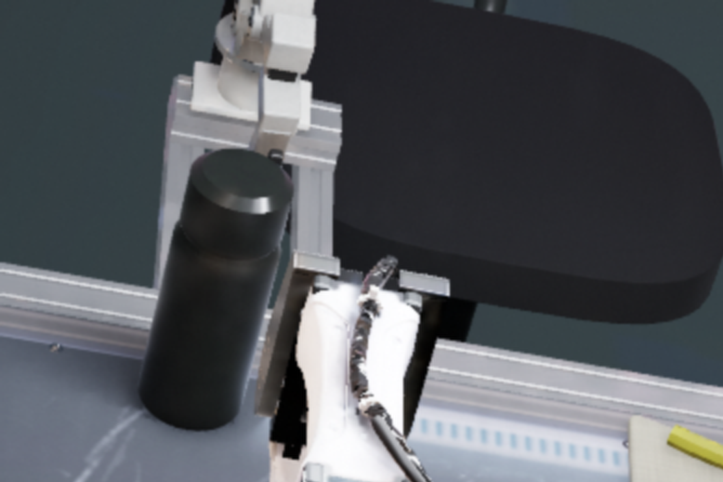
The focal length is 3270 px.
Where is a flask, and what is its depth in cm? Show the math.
Pixel: (207, 380)
Edges: (180, 427), (249, 150)
Apparent size = sqrt((249 - 180)^2 + (427 - 150)^2) = 285 px
Real size: about 22.2 cm
Depth = focal length * real size / apparent size = 3270 * 22.2 / 285 = 254.7 cm
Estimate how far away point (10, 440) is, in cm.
238.0
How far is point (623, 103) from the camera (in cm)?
349.5
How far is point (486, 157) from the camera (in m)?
3.345
